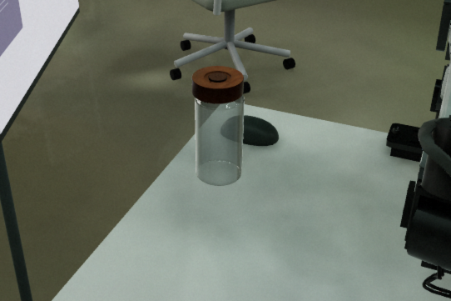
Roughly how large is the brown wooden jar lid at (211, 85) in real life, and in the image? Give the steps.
True size ≈ 7.7 cm
Edges: (192, 85), (243, 85)
Apparent size = 243 - 192 = 51 px
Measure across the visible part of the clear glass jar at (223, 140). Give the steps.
True size ≈ 7.4 cm
Edges: (195, 140), (242, 140)
Apparent size = 242 - 195 = 47 px
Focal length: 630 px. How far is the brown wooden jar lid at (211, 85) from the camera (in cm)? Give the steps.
Depth = focal length · true size / apparent size = 630 · 7.7 / 51 = 95.1 cm
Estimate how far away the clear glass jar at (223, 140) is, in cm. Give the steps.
Depth = focal length · true size / apparent size = 630 · 7.4 / 47 = 99.2 cm
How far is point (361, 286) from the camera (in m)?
0.817
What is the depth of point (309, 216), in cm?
94.3
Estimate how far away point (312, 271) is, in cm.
84.2
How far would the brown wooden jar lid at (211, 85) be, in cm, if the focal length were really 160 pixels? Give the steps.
Depth = focal length · true size / apparent size = 160 · 7.7 / 51 = 24.2 cm
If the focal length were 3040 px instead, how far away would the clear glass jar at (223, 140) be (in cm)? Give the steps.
Depth = focal length · true size / apparent size = 3040 · 7.4 / 47 = 478.6 cm
